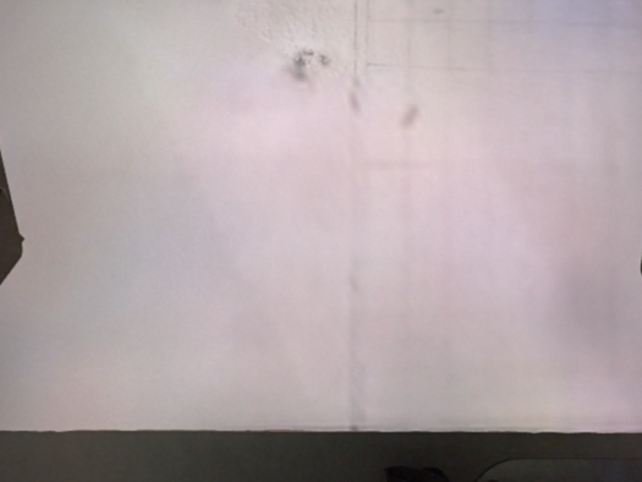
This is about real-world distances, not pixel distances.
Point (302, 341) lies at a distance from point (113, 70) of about 155 mm.
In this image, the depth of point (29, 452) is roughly 953 mm.
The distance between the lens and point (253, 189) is 318 mm.
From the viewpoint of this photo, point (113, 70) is 321 mm away.
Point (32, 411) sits 309 mm from the camera.
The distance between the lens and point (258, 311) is 314 mm.
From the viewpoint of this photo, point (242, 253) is 316 mm away.
